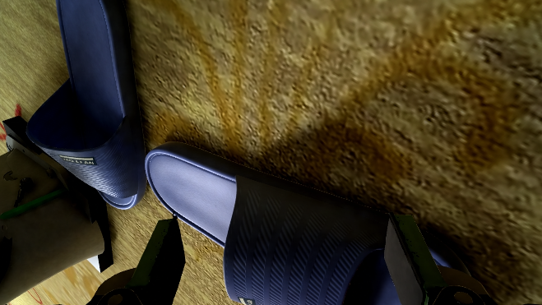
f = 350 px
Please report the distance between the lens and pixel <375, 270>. ~218mm
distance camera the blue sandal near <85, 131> ~369mm
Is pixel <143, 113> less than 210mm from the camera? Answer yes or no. no
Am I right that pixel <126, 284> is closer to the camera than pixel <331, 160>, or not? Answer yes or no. yes
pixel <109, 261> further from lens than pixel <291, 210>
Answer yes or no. yes
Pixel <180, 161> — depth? ~278mm
